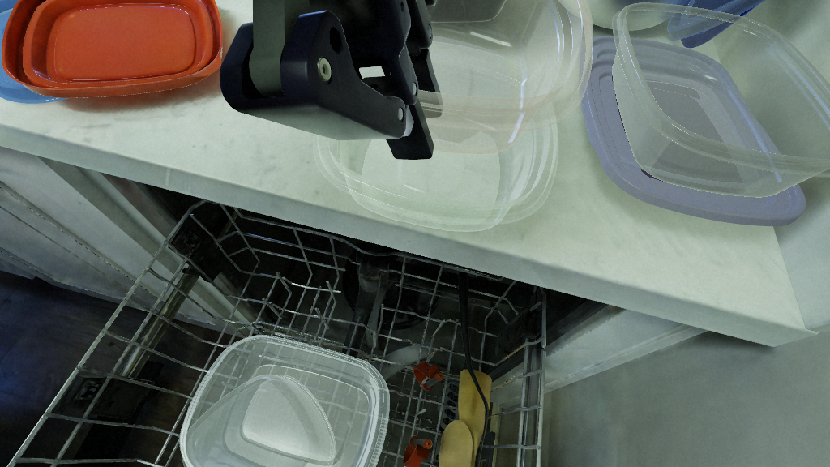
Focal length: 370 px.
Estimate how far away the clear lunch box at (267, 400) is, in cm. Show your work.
Real size: about 22.4 cm
Endpoints: (191, 400), (389, 400)
Size in the image = 389 - 191 = 198 px
Distance = focal length * real size / size in the image = 370 * 22.4 / 198 = 41.9 cm
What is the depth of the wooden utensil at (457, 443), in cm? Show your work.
Real size: about 4.6 cm
Endpoints: (440, 443), (472, 443)
Size in the image = 472 - 440 = 32 px
Distance = focal length * real size / size in the image = 370 * 4.6 / 32 = 53.2 cm
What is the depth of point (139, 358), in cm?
49.4
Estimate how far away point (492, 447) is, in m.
0.515
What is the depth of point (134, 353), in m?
0.495
